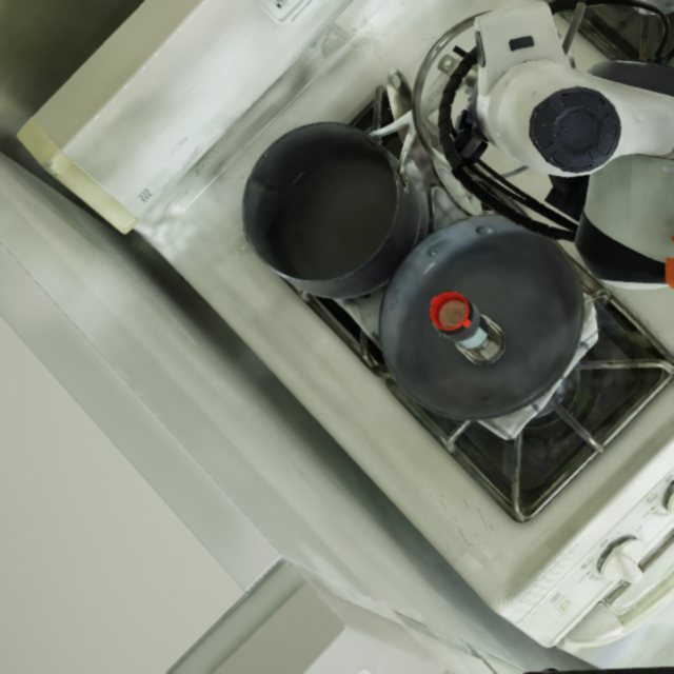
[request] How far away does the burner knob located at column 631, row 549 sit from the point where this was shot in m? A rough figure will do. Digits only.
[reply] 2.4
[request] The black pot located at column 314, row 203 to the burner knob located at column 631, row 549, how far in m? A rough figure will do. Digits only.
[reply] 0.5
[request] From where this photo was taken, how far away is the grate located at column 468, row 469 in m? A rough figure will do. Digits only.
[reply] 2.5
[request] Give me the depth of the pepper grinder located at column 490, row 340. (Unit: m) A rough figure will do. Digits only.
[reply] 2.4
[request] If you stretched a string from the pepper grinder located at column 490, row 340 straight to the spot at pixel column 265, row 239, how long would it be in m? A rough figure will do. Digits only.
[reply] 0.3
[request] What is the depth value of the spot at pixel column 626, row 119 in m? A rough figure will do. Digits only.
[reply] 2.0
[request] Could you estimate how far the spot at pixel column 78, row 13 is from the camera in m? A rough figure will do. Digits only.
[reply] 2.6
